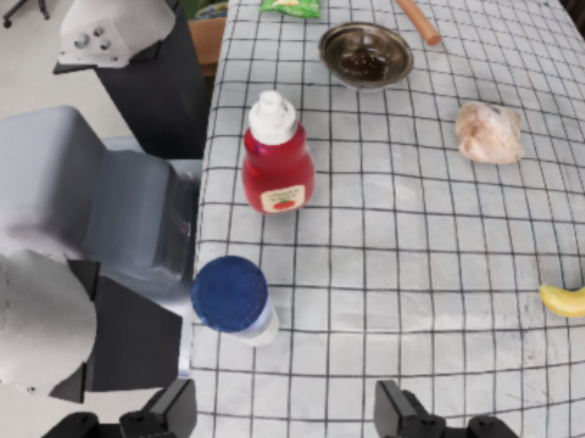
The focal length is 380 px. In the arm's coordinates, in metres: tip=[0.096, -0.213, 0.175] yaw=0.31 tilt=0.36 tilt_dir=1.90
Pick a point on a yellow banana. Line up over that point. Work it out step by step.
Yellow banana: pixel (555, 297)
Spot straight below the gripper: (293, 382)
Gap right in the picture ≈ 0.307 m
Gap up in the picture ≈ 0.075 m
Picture right, in the arm's axes = (cos(yaw), sin(yaw)) = (cos(0.31), sin(0.31)) = (0.952, 0.305)
Picture up, in the arm's axes = (-sin(yaw), cos(yaw)) = (-0.305, 0.952)
Move = gap right · picture right + gap up · picture up = 0.307 · (0.952, 0.305) + 0.075 · (-0.305, 0.952) = (0.269, 0.165) m
Goal = tip + move = (0.096, -0.213) + (0.269, 0.165) = (0.365, -0.048) m
Distance to move = √(0.269² + 0.165²) = 0.316 m
Lined up before moving (within 0.02 m)? 0.316 ≥ 0.02, so no
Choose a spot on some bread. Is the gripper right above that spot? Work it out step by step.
Bread: pixel (502, 132)
Spot straight below the gripper: (293, 382)
Gap right in the picture ≈ 0.270 m
Gap up in the picture ≈ 0.290 m
Picture right, in the arm's axes = (cos(yaw), sin(yaw)) = (cos(0.31), sin(0.31)) = (0.952, 0.305)
Picture up, in the arm's axes = (-sin(yaw), cos(yaw)) = (-0.305, 0.952)
Move = gap right · picture right + gap up · picture up = 0.270 · (0.952, 0.305) + 0.290 · (-0.305, 0.952) = (0.169, 0.358) m
Goal = tip + move = (0.096, -0.213) + (0.169, 0.358) = (0.265, 0.145) m
Distance to move = √(0.169² + 0.358²) = 0.396 m
Lined up (within 0.02 m)? 0.396 ≥ 0.02, so no
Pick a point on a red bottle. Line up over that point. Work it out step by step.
Red bottle: pixel (275, 180)
Spot straight below the gripper: (293, 382)
Gap right in the picture ≈ -0.016 m
Gap up in the picture ≈ 0.184 m
Picture right, in the arm's axes = (cos(yaw), sin(yaw)) = (cos(0.31), sin(0.31)) = (0.952, 0.305)
Picture up, in the arm's axes = (-sin(yaw), cos(yaw)) = (-0.305, 0.952)
Move = gap right · picture right + gap up · picture up = -0.016 · (0.952, 0.305) + 0.184 · (-0.305, 0.952) = (-0.071, 0.170) m
Goal = tip + move = (0.096, -0.213) + (-0.071, 0.170) = (0.025, -0.043) m
Distance to move = √((-0.071)² + 0.170²) = 0.184 m
Lined up before moving (within 0.02 m)? 0.184 ≥ 0.02, so no
